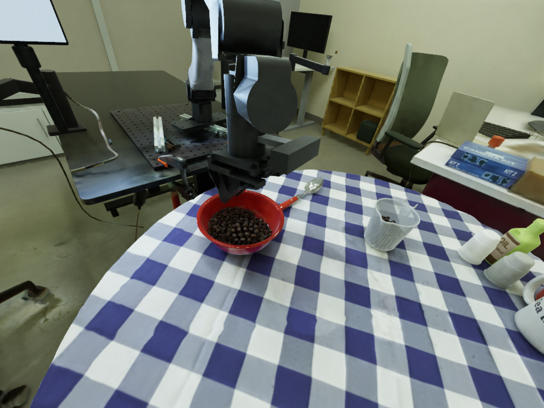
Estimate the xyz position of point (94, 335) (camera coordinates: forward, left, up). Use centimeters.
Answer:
(29.3, 23.5, -17.4)

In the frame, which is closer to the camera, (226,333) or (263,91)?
(263,91)

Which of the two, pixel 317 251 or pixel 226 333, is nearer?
pixel 226 333

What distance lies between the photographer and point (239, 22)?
233 millimetres

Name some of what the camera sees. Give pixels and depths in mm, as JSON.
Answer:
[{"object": "desk chair", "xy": [416, 111], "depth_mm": 1663}, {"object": "translucent container", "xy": [397, 212], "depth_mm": 472}, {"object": "cable", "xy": [99, 164], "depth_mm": 523}, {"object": "blue box", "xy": [495, 163], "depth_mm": 753}, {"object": "white container", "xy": [481, 245], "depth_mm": 440}, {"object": "red bowl", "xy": [271, 214], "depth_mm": 468}]

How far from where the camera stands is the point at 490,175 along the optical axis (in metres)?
0.768

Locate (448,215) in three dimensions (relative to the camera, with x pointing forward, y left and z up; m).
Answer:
(0.587, -0.468, -0.032)

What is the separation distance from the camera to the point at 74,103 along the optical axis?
0.845m

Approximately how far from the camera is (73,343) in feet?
0.929

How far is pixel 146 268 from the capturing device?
37.6 centimetres

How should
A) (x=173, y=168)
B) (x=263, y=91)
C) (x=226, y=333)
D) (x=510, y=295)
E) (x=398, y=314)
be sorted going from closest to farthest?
1. (x=263, y=91)
2. (x=226, y=333)
3. (x=398, y=314)
4. (x=510, y=295)
5. (x=173, y=168)

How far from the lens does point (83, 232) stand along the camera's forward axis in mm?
1315

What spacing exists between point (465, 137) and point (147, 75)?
165.6 centimetres

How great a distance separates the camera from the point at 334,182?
654 millimetres

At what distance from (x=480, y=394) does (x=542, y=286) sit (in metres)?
0.314

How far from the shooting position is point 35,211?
55.08 inches

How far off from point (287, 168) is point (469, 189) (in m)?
0.863

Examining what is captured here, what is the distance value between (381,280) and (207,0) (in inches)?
20.90
